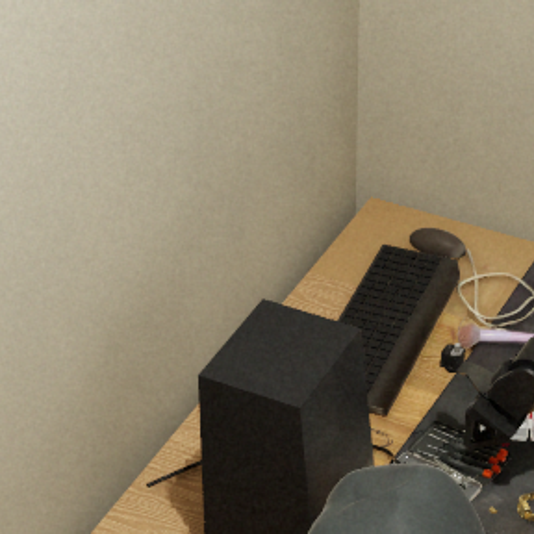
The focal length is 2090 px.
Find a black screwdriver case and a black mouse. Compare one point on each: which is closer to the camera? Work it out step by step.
Black screwdriver case: pixel (436, 442), depth ≈ 288.1 cm
Black mouse: pixel (421, 238), depth ≈ 324.0 cm
Compare the depths: 288.1 < 324.0
Closer: black screwdriver case
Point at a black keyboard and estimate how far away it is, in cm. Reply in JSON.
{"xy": [394, 343], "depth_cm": 303.6}
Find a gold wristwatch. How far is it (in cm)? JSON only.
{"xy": [527, 512], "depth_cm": 274.6}
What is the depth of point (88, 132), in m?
2.495
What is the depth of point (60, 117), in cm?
242.4
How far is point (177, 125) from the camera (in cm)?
271.1
